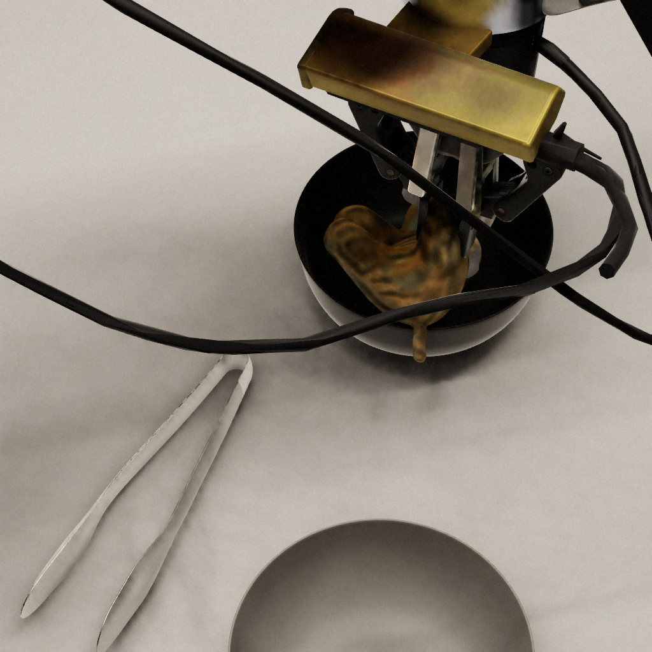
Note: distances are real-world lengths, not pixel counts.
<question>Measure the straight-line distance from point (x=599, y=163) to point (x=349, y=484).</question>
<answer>31.5 cm.</answer>
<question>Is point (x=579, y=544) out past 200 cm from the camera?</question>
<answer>No.</answer>
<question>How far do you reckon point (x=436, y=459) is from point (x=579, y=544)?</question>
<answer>10.6 cm.</answer>
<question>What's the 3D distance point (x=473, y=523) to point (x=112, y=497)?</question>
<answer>22.6 cm.</answer>
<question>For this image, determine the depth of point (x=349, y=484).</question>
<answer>108.6 cm.</answer>
